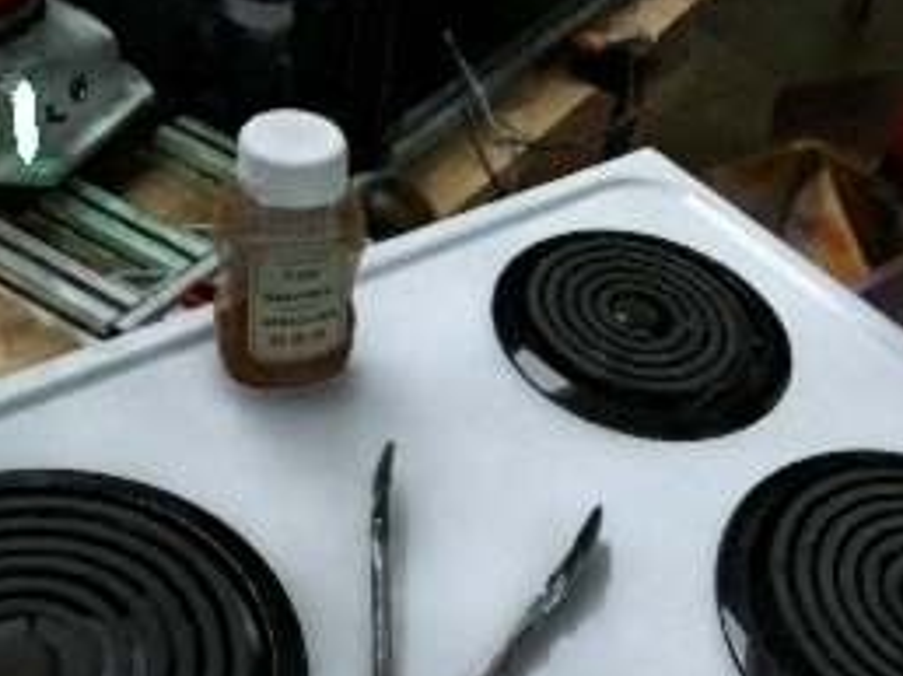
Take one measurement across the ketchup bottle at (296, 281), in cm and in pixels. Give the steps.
Actual size ≈ 6.7 cm
Edge pixels: (220, 281), (352, 281)
Size in pixels = 352 − 220 = 132 px
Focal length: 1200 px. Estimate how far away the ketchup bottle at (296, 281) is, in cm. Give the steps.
Distance from the camera = focal length × actual size / size in pixels = 1200 × 6.7 / 132 = 60.9 cm
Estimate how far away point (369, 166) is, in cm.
103.7
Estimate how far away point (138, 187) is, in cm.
103.2
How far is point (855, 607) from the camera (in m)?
0.610
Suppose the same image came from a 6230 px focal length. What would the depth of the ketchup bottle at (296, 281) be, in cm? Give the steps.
Distance from the camera = focal length × actual size / size in pixels = 6230 × 6.7 / 132 = 316.2 cm
